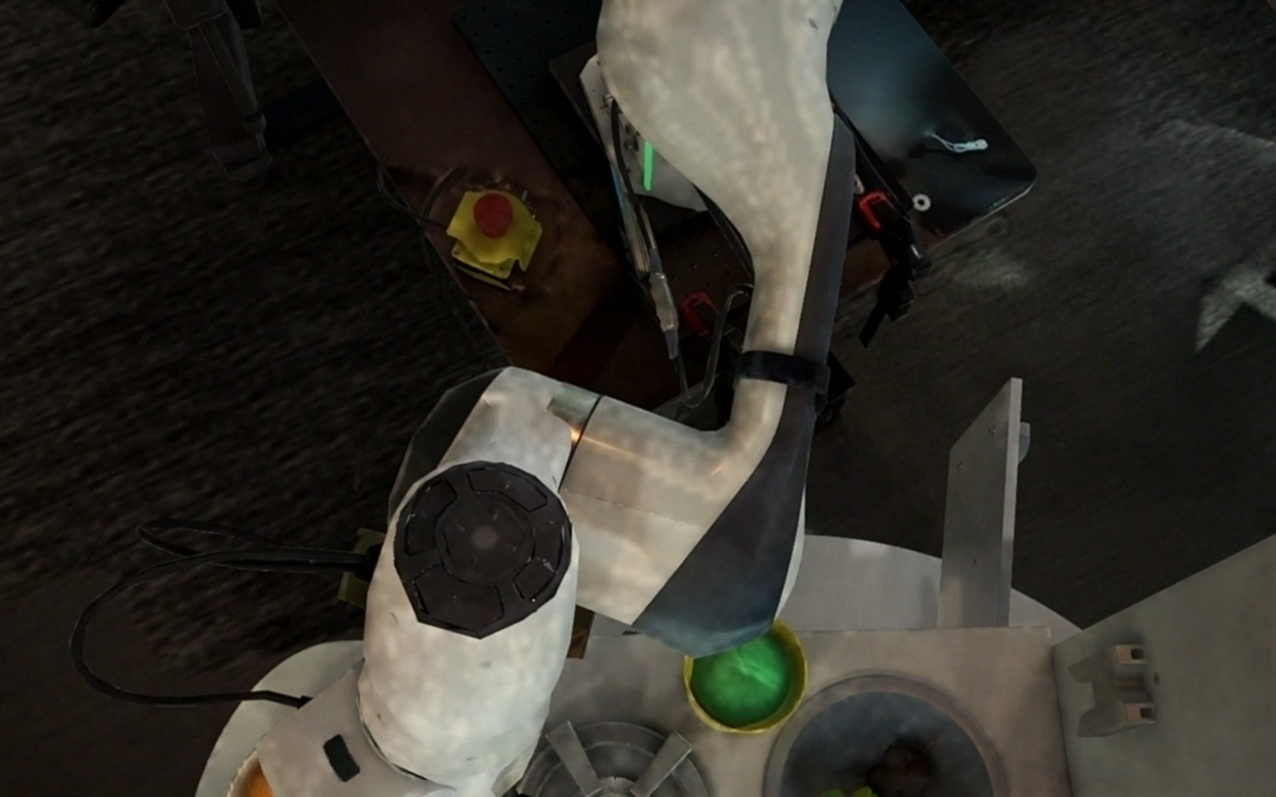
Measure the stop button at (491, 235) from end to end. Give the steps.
True size ≈ 9.4 cm
Edge pixels: (473, 279), (510, 194)
Apparent size = √((510 - 473)² + (279 - 194)²) = 93 px
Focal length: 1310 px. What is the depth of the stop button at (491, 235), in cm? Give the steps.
Depth = focal length · true size / apparent size = 1310 · 9.4 / 93 = 132.4 cm
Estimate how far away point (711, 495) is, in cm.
57.6
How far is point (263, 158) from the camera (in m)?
0.879
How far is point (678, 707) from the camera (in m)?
0.884
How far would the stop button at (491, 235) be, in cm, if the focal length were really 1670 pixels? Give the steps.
Depth = focal length · true size / apparent size = 1670 · 9.4 / 93 = 168.8 cm
